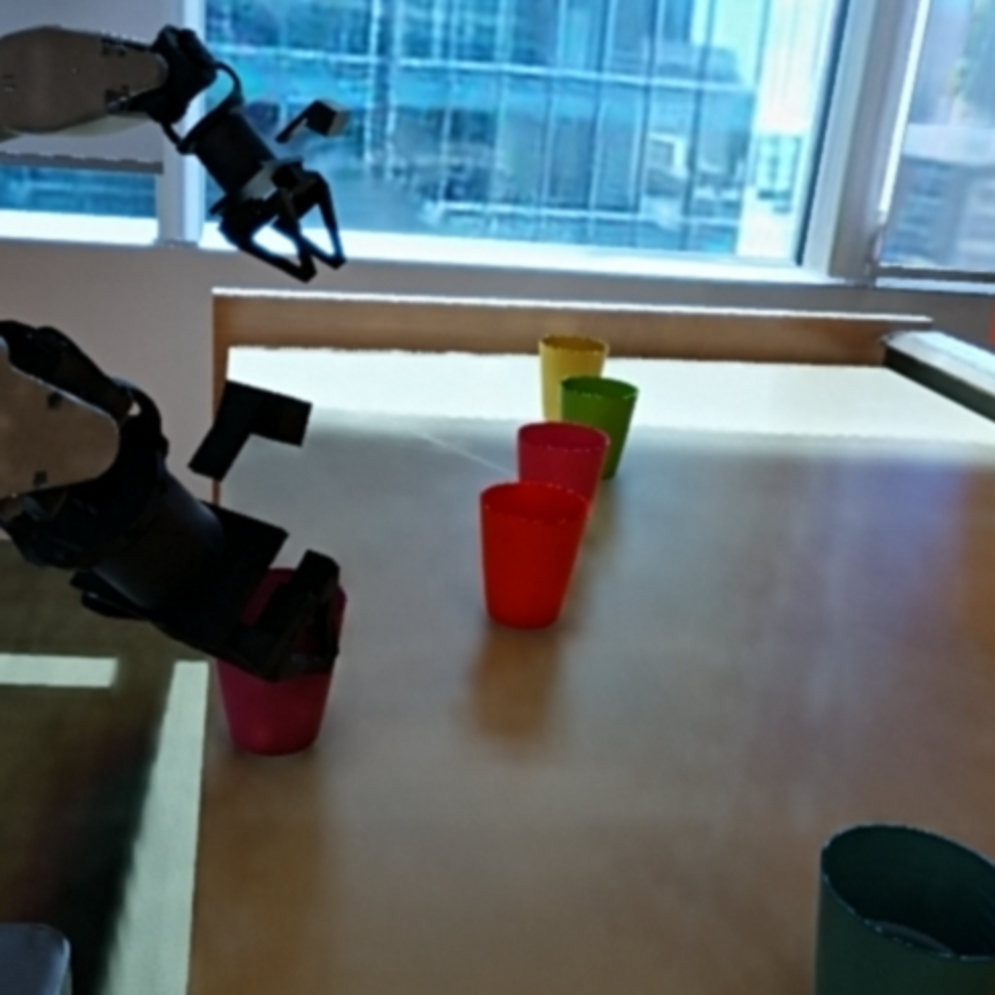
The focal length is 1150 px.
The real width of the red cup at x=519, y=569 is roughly 0.07 metres.
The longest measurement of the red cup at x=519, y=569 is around 0.11 metres.
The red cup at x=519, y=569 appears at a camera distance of 0.79 metres.
